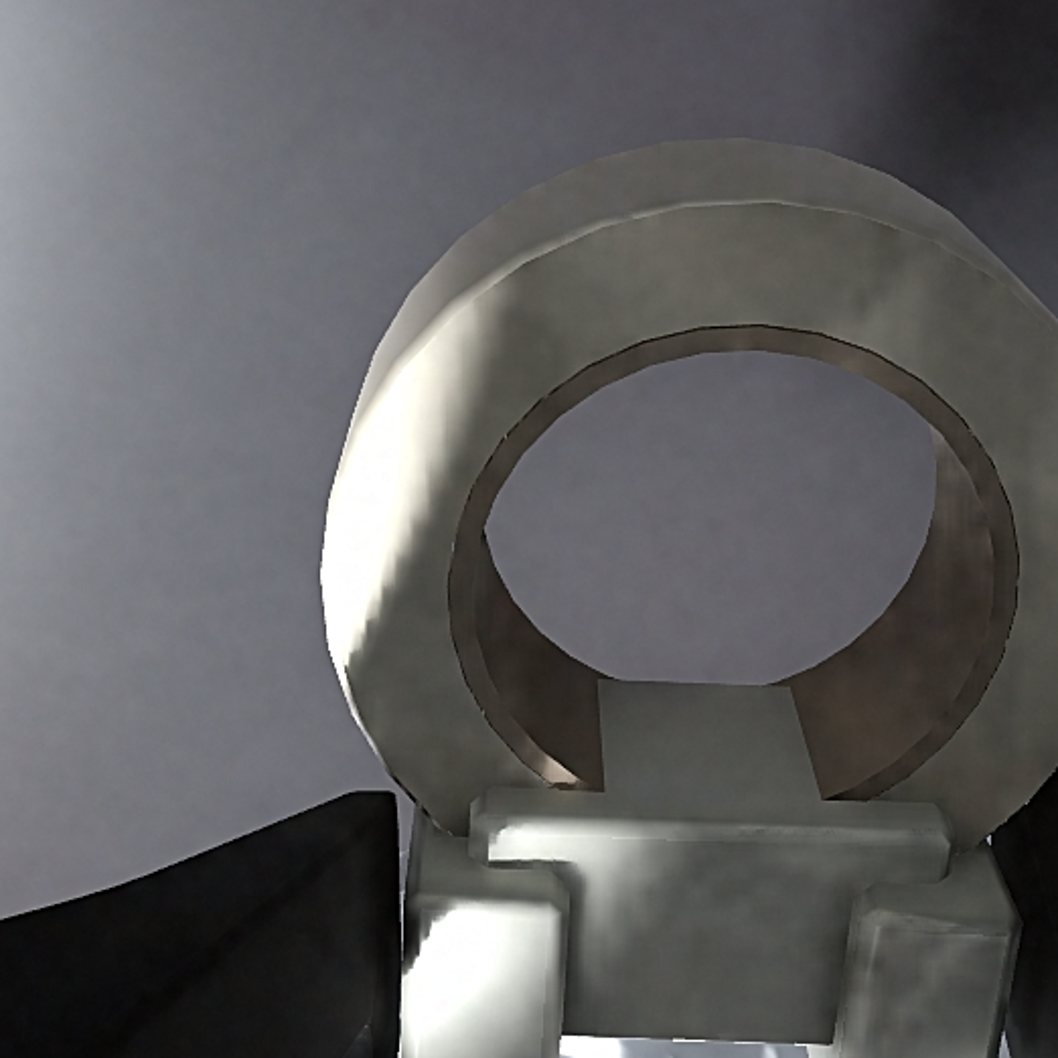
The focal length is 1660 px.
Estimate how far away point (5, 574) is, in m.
0.160
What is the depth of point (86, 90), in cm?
14.2
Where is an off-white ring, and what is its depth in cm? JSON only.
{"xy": [572, 838], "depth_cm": 8.0}
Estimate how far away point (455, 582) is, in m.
0.078
